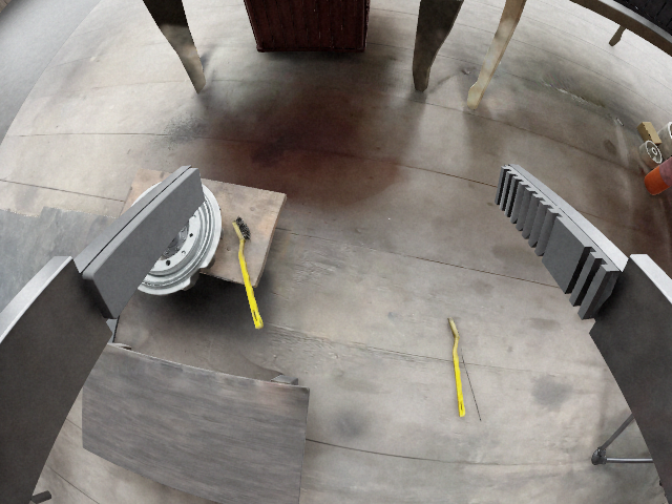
1. Does the low wooden platform @ column 153, row 406 sit beyond the 700 millimeters mark from the camera?
Options: Yes | No
No
2. How far into the scene is the yellow brush @ column 242, row 231, counting from the camera?
Options: 531 millimeters | 1005 millimeters
531 millimeters
3. Estimate how far from the lens the point at column 470, row 105 is.
Options: 1734 millimeters | 1085 millimeters | 679 millimeters | 424 millimeters
679 millimeters
4. The point at column 280, row 101 is it farther from camera than the point at column 322, row 363?
Options: Yes | No
Yes
5. Pick the farther one: the point at column 405, row 229 or the point at column 521, row 65.
Options: the point at column 405, row 229 | the point at column 521, row 65
the point at column 521, row 65
